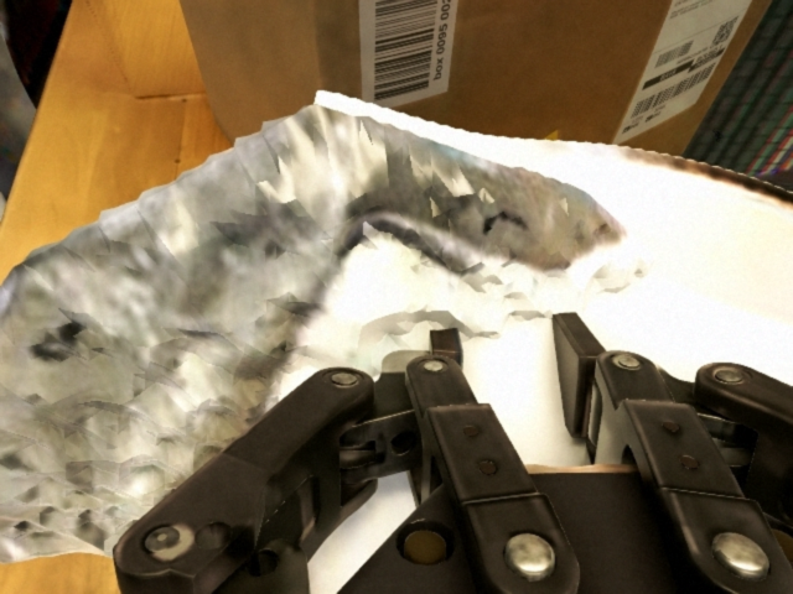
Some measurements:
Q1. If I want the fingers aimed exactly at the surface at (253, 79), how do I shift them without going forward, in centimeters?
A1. Left by 12.4 centimetres, up by 5.2 centimetres.

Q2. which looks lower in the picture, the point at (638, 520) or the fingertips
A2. The point at (638, 520).

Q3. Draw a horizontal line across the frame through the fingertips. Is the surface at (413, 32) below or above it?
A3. Above.

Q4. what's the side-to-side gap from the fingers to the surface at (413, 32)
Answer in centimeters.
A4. Left by 1.6 centimetres.

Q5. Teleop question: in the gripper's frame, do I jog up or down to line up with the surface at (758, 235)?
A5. Up.

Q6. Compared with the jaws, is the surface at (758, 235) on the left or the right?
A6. Right.

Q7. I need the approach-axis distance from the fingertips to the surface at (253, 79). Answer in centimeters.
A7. ~29.7 centimetres.

